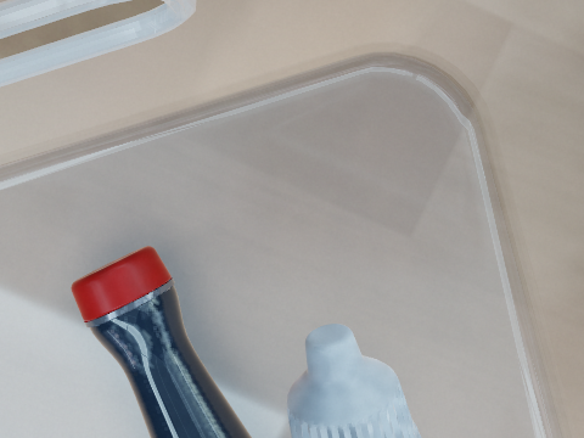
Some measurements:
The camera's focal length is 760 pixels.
From the dark blue shaker at (168, 376) to point (77, 27) it is 2.8 in.
Looking at the dark blue shaker at (168, 376) and point (295, 432), what sits nearer the lens is point (295, 432).
The distance from the camera to point (77, 27) is 6.0 in.
Between point (383, 414) and point (125, 312), the greater distance from the camera belongs to point (125, 312).
Out of point (104, 315) and point (352, 422), the one further from the camera is point (104, 315).
Measured in 3D, the distance from point (104, 315) to point (150, 323) is 0.3 in.
The distance between the lens and point (150, 323) is 5.5 in.
